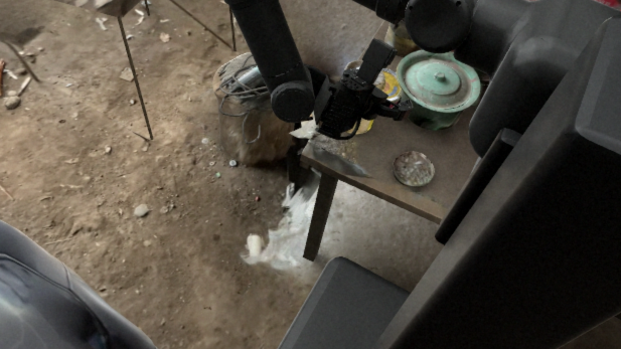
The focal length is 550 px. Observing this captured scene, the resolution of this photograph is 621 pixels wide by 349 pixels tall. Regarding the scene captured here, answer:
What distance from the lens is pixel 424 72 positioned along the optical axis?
1367 millimetres

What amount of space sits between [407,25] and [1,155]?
182.8 centimetres

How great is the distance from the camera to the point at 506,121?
2.126 feet

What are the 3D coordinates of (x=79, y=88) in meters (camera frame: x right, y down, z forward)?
(-0.943, -0.353, 2.224)

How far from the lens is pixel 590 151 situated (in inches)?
15.54

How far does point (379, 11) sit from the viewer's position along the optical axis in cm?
71.8

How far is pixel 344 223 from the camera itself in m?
1.99

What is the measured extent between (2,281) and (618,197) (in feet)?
2.81

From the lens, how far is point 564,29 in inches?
23.69

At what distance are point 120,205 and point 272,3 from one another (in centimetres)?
131.4

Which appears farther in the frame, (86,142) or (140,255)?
(86,142)

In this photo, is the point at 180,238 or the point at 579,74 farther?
the point at 180,238

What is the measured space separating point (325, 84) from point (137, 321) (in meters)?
1.12

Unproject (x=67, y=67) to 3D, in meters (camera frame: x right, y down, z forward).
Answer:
(-1.012, -0.445, 2.278)

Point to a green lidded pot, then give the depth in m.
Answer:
[447,120], 1.357 m

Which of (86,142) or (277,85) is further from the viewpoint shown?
(86,142)

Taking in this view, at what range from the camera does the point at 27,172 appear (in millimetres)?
1983

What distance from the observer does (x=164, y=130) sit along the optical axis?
214.8 centimetres
